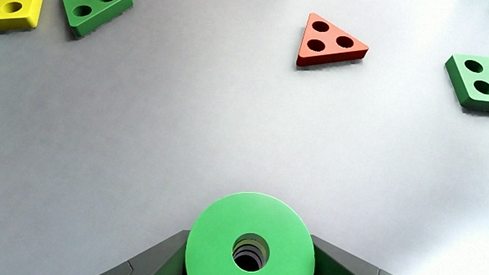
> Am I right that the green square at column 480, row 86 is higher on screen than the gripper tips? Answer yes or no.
Yes.
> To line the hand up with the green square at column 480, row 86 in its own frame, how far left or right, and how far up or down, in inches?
right 6.5, up 2.7
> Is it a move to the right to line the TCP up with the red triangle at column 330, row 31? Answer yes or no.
Yes.
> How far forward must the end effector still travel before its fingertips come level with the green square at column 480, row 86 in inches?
3.3
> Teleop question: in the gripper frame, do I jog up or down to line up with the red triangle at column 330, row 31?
up
